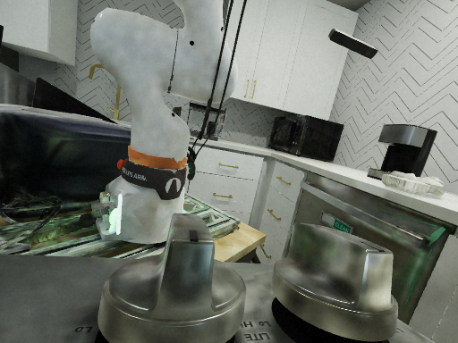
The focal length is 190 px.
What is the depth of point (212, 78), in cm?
34.7
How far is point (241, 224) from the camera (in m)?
0.630
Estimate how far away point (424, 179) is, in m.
0.637
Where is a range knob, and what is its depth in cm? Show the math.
Location: (324, 292)
Endpoints: (324, 330), (355, 235)
Size in the image = √((355 − 324)² + (330 − 235)²) = 100 px
Real size ≈ 3.8 cm
Depth = focal length × real size / size in the image = 190 × 3.8 / 100 = 7.2 cm
